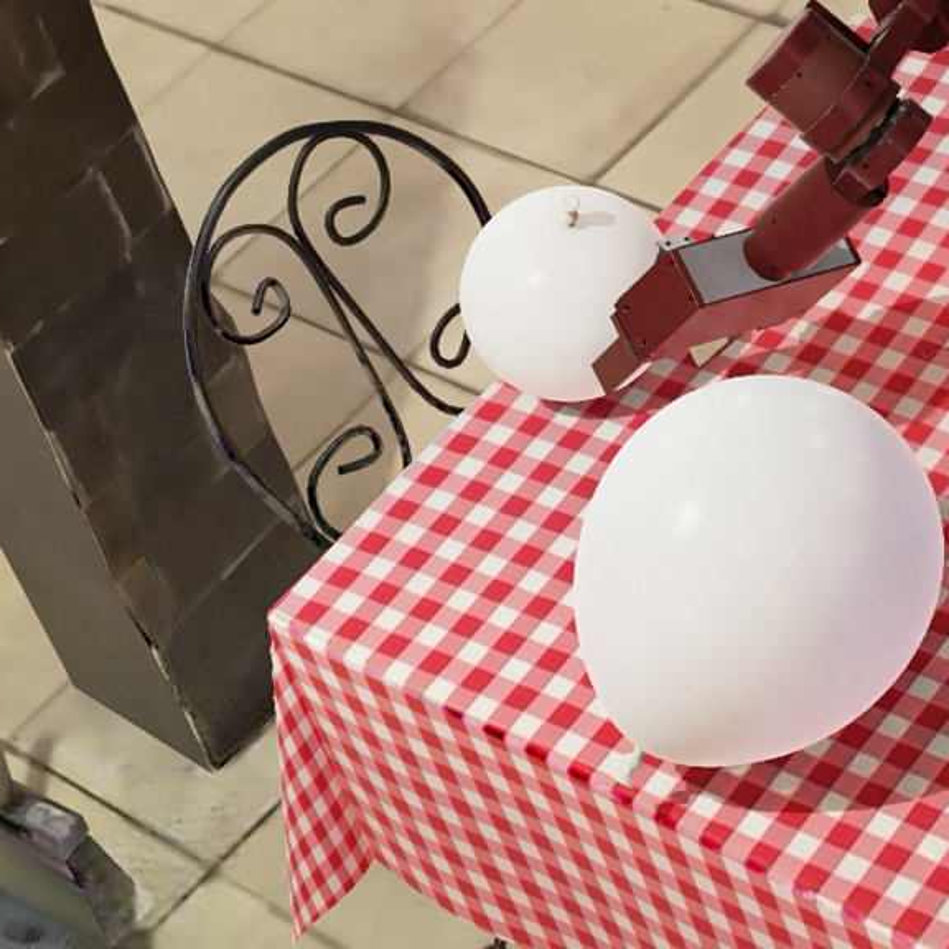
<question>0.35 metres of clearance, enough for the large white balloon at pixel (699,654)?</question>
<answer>Yes</answer>
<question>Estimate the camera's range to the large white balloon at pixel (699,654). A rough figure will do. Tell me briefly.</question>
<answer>The z-distance from the camera to the large white balloon at pixel (699,654) is 1.9 metres.</answer>
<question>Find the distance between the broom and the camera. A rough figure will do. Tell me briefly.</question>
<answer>From where the picture was taken, the broom is about 3.0 metres away.</answer>
